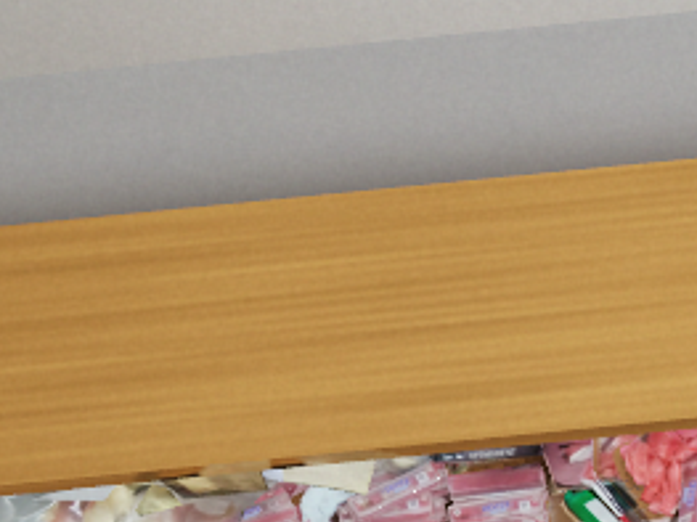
(1) What distance separates the point at [377, 494] from the camera (metres)?
Solution: around 2.68m
(2) distance from camera to the point at [11, 512] (metres)?
Solution: around 2.64m
(3) distance camera the point at [557, 467]
In metres, please.
Solution: around 2.70m
(4) How far back from the lens is the point at [375, 515] (metres)?
Solution: around 2.68m
(5) What is the direct line distance between the point at [375, 515] and the point at [11, 512] (metres)?
Solution: around 0.34m
(6) How far does the camera sit from the point at [356, 520] (metres)?
Solution: around 2.68m
